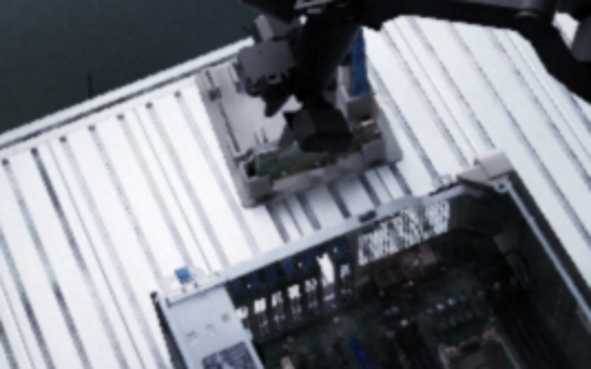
In this picture, how far from the camera is point (220, 312)? A rough figure will do. Tell me briefly.

About 5 ft from the camera.

If I'm looking through this camera, how far away is point (229, 328)? A rough figure will do. Tell me briefly.

That's 5 ft.

farther from camera: point (510, 135) than point (308, 25)? Return a boolean.

True

Measure how far point (171, 197) and point (308, 25) are from each other. A rough figure will do. Tell me briefly.

Close to 1 ft.

What distance is point (171, 197) from the camera at? A rough figure will do. Tell me briefly.

It's 6 ft away.

Along the viewing direction, how far away is point (240, 290)? A rough figure will do. Tell me briefly.

Somewhere near 5 ft.

